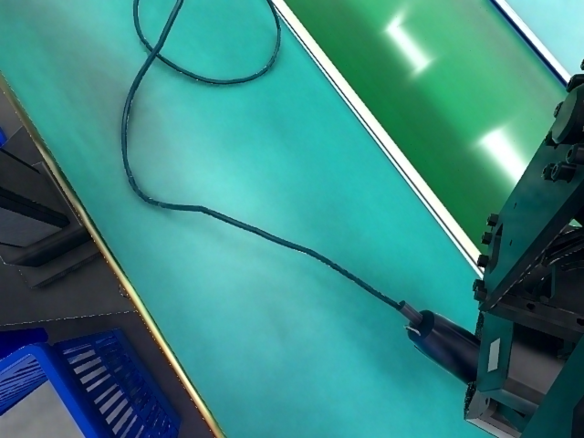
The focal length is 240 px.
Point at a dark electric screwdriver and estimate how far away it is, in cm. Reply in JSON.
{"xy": [441, 333], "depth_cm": 20.8}
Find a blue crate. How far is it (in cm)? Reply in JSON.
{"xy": [59, 379], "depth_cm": 44.1}
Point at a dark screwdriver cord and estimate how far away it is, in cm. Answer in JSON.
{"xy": [155, 54], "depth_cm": 27.0}
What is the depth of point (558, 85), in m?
0.542
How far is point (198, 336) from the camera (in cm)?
24.7
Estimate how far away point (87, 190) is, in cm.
25.7
